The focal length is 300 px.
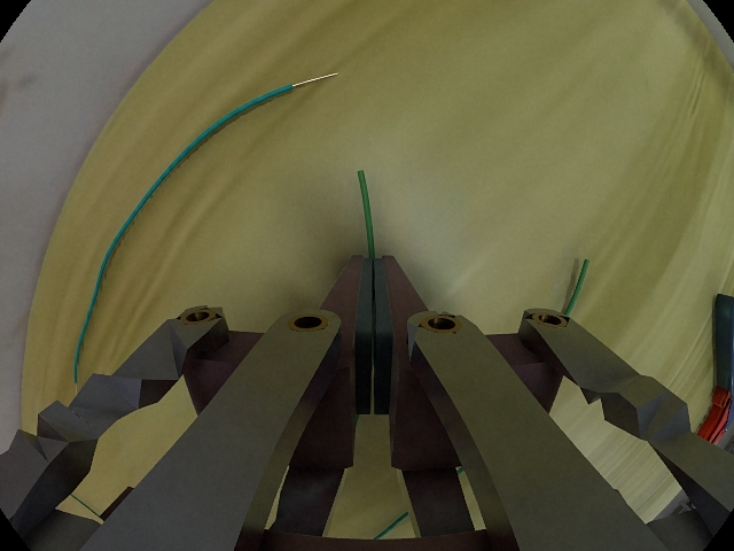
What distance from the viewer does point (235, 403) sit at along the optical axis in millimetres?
24

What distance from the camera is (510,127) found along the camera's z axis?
0.341ft

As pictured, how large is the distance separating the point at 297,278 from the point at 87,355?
0.15m

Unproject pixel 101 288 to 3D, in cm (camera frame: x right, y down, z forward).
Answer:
(-14.3, 0.7, 11.7)

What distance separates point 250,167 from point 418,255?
75 millimetres

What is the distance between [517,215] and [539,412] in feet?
0.34

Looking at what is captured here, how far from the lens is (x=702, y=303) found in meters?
0.11

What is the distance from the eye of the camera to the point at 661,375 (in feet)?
0.39

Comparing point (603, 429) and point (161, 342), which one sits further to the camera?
point (603, 429)

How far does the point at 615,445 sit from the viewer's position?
0.406ft

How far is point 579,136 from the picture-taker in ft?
0.34

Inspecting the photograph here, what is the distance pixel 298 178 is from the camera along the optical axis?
4.29 inches

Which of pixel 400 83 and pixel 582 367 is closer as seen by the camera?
pixel 582 367

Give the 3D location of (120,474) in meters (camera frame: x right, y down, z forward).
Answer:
(-0.187, 0.151, 0.136)

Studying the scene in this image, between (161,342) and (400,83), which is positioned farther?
(400,83)

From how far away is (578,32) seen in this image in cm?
9.4

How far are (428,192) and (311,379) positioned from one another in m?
0.10
